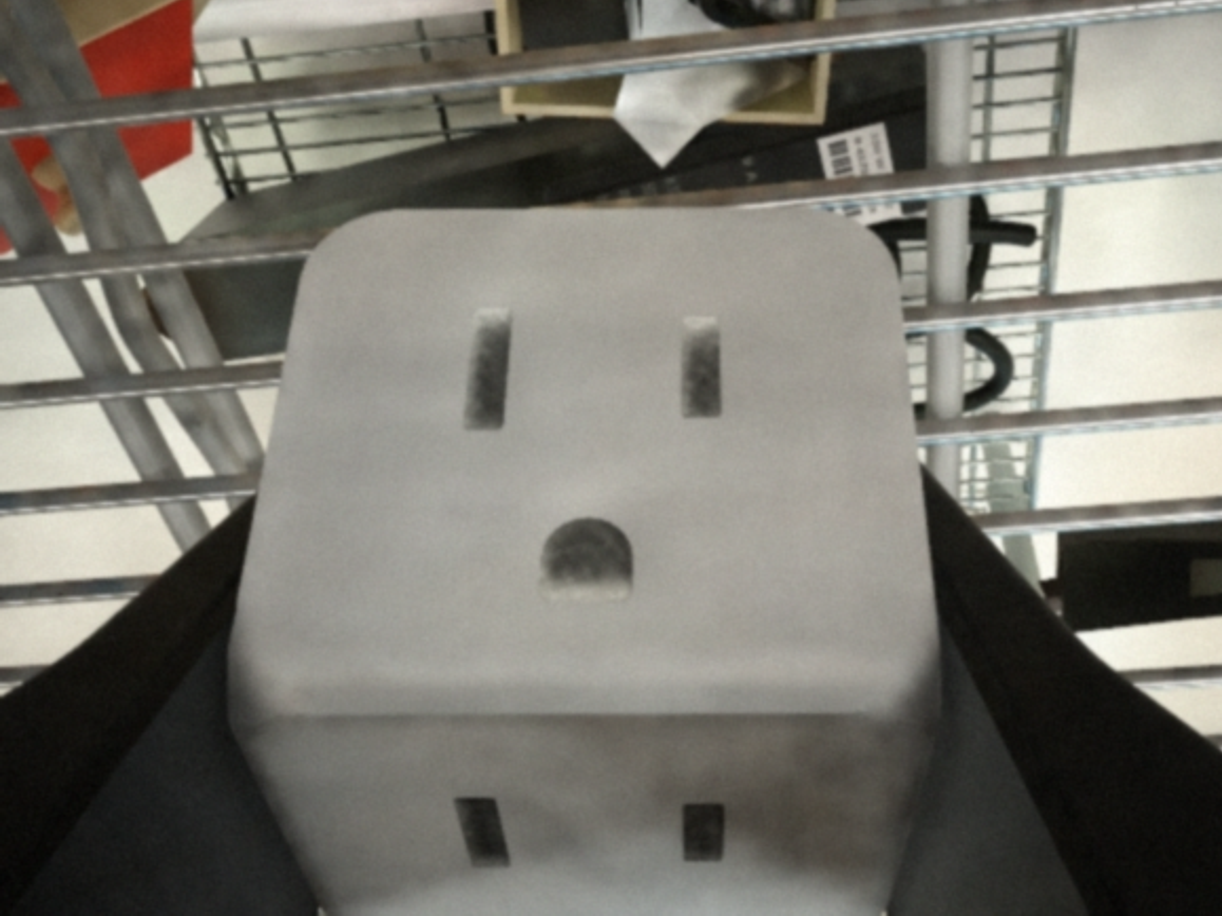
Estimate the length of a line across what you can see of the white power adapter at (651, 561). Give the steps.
Actual span ≈ 3.7 cm
Edge pixels: (244, 561), (930, 561)
Apparent span = 930 - 244 = 686 px
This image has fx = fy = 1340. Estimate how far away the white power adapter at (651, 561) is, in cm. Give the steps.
Depth = focal length × actual span / apparent span = 1340 × 3.7 / 686 = 7.2 cm
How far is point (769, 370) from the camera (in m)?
0.080
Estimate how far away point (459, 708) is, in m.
0.068
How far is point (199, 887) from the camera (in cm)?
6.8
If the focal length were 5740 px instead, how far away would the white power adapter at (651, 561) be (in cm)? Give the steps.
Depth = focal length × actual span / apparent span = 5740 × 3.7 / 686 = 31.0 cm
